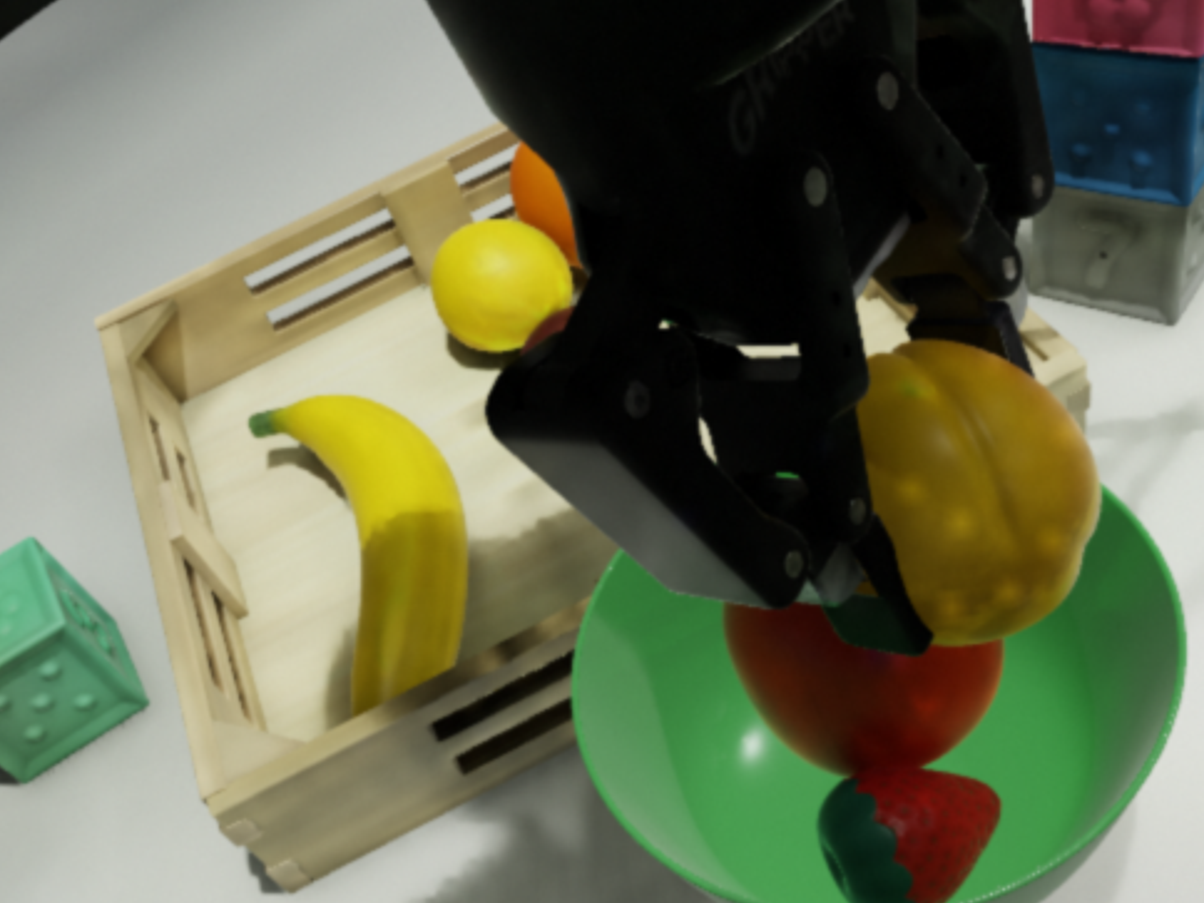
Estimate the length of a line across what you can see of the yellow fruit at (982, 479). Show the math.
Actual span ≈ 6.0 cm
Edges: (926, 340), (1039, 621)
Span in the image = √((1039 − 926)² + (621 − 340)²) = 303 px
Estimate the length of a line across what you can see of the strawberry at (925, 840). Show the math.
Actual span ≈ 4.5 cm
Edges: (819, 840), (989, 840)
Span in the image = 989 − 819 = 170 px
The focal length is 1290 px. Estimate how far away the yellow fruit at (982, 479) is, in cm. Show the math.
Distance = focal length × actual span ÷ span in the image = 1290 × 6.0 ÷ 303 = 25.5 cm
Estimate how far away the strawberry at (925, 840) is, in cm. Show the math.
Distance = focal length × actual span ÷ span in the image = 1290 × 4.5 ÷ 170 = 34.1 cm
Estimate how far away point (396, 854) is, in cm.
42.1
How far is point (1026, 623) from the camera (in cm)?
26.2
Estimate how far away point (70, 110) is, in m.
0.81
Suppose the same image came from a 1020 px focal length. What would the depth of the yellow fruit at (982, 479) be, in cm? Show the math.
Distance = focal length × actual span ÷ span in the image = 1020 × 6.0 ÷ 303 = 20.2 cm
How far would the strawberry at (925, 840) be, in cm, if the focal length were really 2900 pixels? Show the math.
Distance = focal length × actual span ÷ span in the image = 2900 × 4.5 ÷ 170 = 76.8 cm
